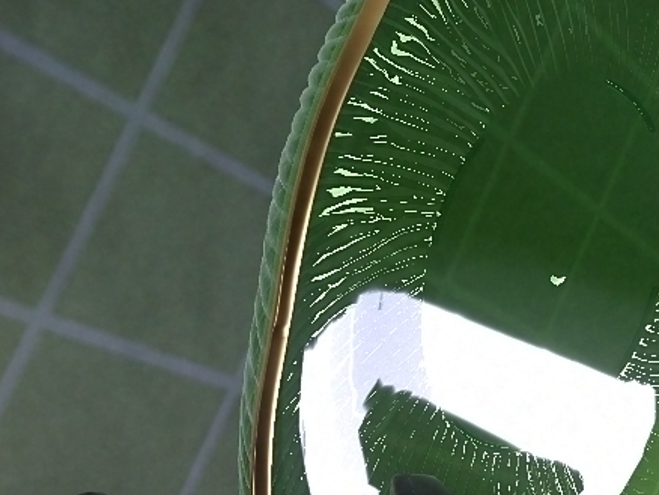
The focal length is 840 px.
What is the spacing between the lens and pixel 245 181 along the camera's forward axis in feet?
0.538

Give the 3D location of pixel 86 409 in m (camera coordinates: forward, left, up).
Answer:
(0.154, 0.045, -0.030)

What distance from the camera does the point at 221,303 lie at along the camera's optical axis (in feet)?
0.550

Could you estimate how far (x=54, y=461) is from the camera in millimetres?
153

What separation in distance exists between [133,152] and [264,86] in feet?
0.100

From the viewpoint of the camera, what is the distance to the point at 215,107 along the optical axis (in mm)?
155

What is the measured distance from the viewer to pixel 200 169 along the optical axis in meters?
0.157

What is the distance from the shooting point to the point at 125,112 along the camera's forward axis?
5.64 inches

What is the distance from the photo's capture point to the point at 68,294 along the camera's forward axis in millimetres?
145

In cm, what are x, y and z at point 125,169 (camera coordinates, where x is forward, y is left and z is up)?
(14.6, 3.6, 1.4)

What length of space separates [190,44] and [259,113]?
21 mm

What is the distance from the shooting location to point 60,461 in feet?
0.504

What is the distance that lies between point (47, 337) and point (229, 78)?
0.189 feet

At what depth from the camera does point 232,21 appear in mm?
153

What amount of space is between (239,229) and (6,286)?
0.156 ft

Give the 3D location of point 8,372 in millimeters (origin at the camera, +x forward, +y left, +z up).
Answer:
(142, 55, -21)

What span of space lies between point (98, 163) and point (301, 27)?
5.0 centimetres
